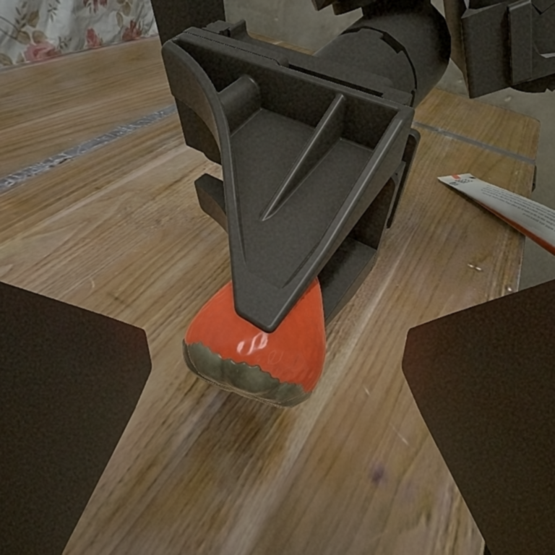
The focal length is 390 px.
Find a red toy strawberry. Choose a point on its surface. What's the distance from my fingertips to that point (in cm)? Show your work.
Where the fingertips would meet: at (276, 346), depth ≈ 9.1 cm
Red toy strawberry: at (230, 341), depth ≈ 10.0 cm
Ahead = object depth - fingertip depth = 10.0 - 9.1 = 0.9 cm
Right of the fingertips ≈ -1.2 cm
Down from the fingertips ≈ 0.0 cm
Straight-line distance = sqrt(ahead^2 + right^2 + down^2) = sqrt(0.9^2 + (-1.2)^2 + 0.0^2) = 1.5 cm
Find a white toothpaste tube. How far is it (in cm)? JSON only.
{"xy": [536, 215], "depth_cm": 40.5}
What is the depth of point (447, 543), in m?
0.205
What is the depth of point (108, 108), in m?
0.518
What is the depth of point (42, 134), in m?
0.449
